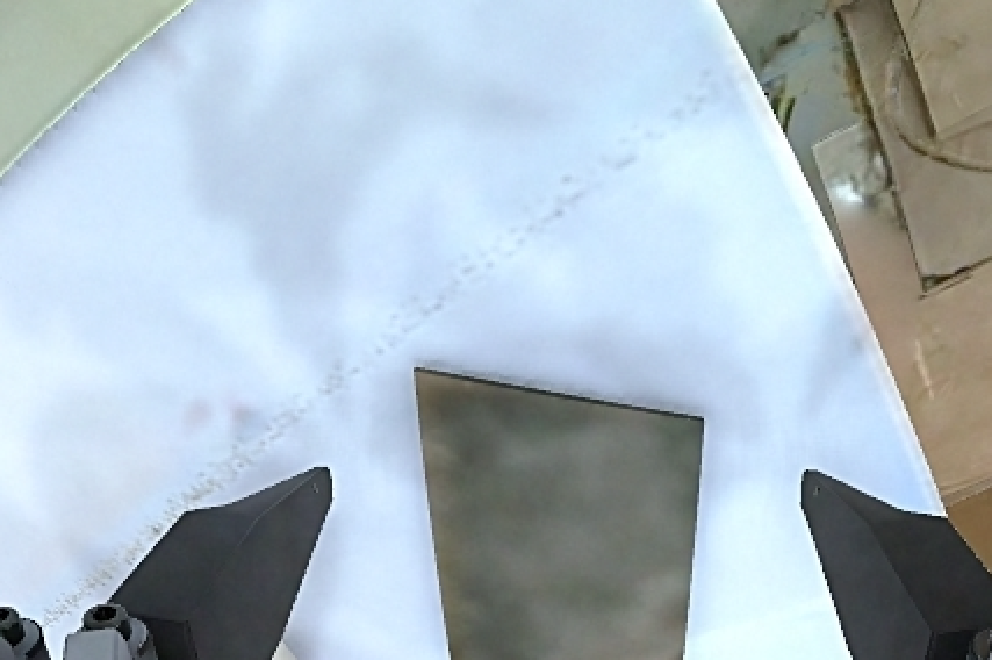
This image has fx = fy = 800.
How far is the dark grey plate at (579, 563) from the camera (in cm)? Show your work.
Actual size ≈ 5.4 cm
Edge pixels: (434, 543), (692, 565)
Apparent size = √((692 − 434)² + (565 − 543)²) = 259 px
Depth = focal length × actual size / apparent size = 800 × 5.4 / 259 = 16.7 cm
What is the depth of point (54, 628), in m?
0.187
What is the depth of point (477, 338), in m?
0.136
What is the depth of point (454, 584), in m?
0.164
